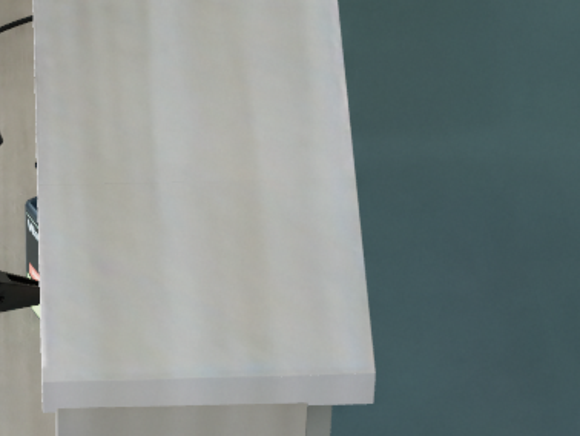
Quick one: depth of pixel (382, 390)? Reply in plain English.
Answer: It's roughly 368 cm from the lens.
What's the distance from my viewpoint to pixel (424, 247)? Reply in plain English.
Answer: That's 381 cm.
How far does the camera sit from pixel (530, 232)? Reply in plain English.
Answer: The camera is 383 cm from pixel (530, 232).
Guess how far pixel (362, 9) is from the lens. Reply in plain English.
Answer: It's about 404 cm away.
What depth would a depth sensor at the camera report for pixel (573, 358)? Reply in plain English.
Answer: It's roughly 372 cm from the lens.
